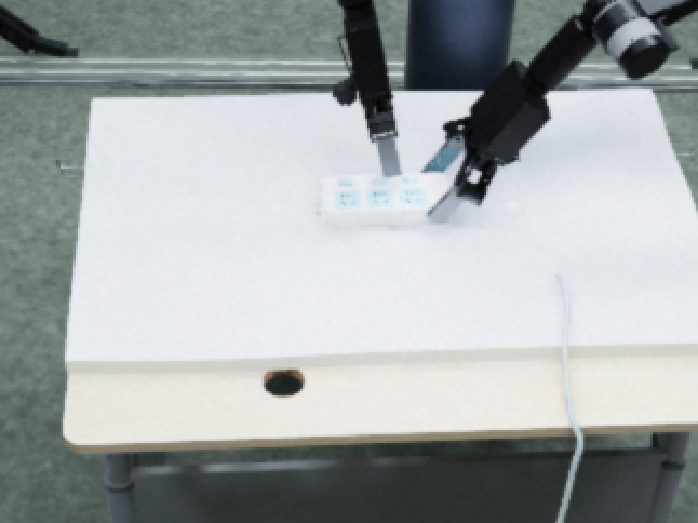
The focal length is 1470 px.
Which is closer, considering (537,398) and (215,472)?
(537,398)

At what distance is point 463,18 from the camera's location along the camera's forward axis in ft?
6.786

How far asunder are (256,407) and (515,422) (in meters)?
0.297

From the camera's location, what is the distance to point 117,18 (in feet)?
10.812

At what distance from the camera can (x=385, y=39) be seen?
326.4cm

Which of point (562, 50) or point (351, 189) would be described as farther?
point (351, 189)

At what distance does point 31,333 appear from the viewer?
2.608 m

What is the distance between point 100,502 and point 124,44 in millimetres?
1223

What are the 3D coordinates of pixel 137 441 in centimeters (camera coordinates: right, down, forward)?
(-23.5, 20.0, 165.9)

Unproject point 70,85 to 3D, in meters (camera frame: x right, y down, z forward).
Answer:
(-0.586, -0.371, 3.110)

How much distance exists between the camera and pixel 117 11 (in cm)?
331.3

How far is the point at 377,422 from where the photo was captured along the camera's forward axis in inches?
66.36

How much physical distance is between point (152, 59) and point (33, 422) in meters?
0.984

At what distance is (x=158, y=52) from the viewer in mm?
3207

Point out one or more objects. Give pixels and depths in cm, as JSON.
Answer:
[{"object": "white power strip", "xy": [379, 210], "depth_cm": 186.6}]

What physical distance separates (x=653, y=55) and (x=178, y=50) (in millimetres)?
1725

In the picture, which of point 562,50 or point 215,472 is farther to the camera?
point 215,472

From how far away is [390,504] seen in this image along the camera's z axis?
197.5 centimetres
